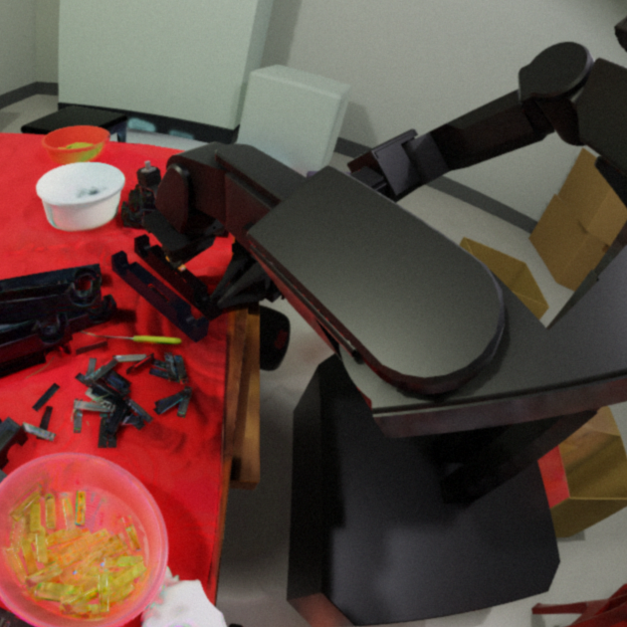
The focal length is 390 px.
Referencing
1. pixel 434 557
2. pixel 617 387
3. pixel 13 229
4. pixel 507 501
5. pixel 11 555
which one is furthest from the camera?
pixel 507 501

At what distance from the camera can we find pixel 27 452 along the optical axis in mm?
314

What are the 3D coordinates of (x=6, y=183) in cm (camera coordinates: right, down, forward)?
(-64.6, -29.0, 62.2)

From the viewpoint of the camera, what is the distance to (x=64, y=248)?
1.776ft

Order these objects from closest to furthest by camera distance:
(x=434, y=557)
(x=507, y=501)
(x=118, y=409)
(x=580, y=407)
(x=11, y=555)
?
1. (x=580, y=407)
2. (x=11, y=555)
3. (x=118, y=409)
4. (x=434, y=557)
5. (x=507, y=501)

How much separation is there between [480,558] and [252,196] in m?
0.779

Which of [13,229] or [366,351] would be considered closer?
[366,351]

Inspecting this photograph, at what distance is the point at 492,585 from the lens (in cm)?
60.1

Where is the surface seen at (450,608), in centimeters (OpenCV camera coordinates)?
(28.1, 52.8, 55.2)

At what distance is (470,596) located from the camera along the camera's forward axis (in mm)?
576

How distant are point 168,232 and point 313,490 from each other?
0.546 m

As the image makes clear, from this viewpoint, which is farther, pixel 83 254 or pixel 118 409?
pixel 83 254

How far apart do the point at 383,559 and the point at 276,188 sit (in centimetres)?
62.9

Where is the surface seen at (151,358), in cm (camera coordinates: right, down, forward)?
(-19.9, 5.7, 45.4)

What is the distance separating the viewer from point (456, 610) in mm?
551

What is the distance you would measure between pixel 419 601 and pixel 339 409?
0.421m

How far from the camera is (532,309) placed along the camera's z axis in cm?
142.0

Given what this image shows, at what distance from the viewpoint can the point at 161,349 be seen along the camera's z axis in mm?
471

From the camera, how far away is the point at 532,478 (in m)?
0.821

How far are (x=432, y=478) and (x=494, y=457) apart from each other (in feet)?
0.569

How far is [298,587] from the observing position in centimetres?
62.7

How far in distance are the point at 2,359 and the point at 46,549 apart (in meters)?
0.229

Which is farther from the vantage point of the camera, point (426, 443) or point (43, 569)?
point (426, 443)
